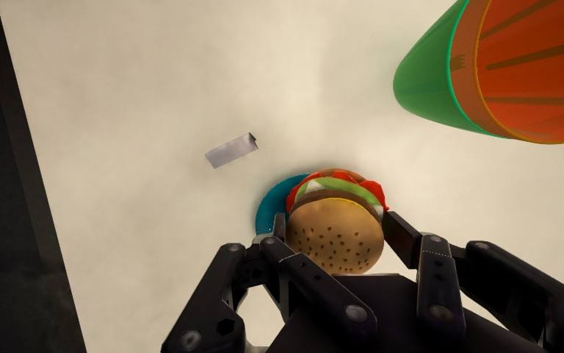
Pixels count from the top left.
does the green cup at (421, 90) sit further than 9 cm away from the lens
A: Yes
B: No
A
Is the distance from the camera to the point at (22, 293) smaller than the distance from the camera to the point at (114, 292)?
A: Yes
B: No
B
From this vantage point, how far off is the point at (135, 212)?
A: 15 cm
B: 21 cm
B
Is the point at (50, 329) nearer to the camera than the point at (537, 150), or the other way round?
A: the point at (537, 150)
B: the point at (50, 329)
A
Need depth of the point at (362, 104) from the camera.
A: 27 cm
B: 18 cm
B
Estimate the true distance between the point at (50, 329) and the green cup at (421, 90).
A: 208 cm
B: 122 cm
A
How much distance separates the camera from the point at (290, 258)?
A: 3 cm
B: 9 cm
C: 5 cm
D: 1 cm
B
